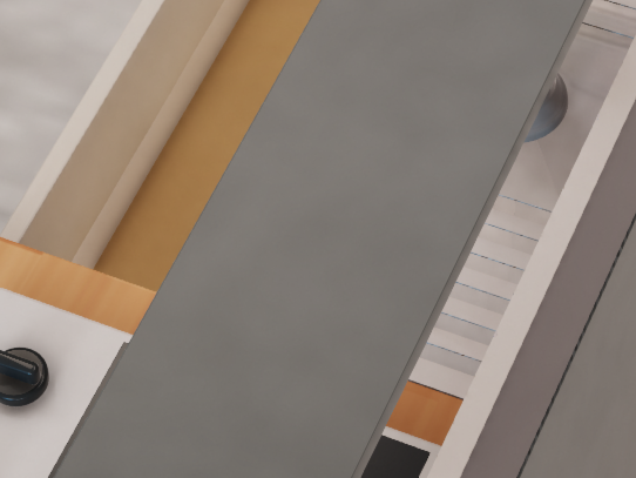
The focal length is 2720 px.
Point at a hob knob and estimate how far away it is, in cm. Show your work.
Pixel: (9, 371)
Edges: (17, 347), (17, 407)
Size in pixels = 407 - 347 = 60 px
Physical size ~ 3.0 cm
Depth = focal length * physical size / size in pixels = 2720 * 3.0 / 60 = 136.0 cm
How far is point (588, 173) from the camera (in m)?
1.279
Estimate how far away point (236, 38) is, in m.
1.610
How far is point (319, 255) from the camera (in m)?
1.052
